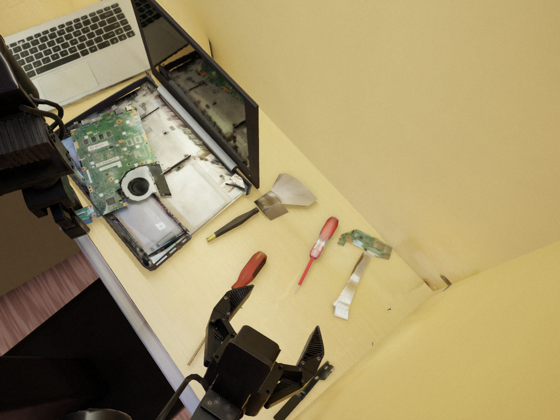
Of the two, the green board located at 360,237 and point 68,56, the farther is point 68,56.
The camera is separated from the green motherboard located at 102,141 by 787mm.
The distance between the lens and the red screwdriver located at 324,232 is 733mm.
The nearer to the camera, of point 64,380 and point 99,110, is point 99,110.
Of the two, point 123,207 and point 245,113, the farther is point 123,207.
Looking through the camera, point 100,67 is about 857mm away.
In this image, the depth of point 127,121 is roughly 807mm.
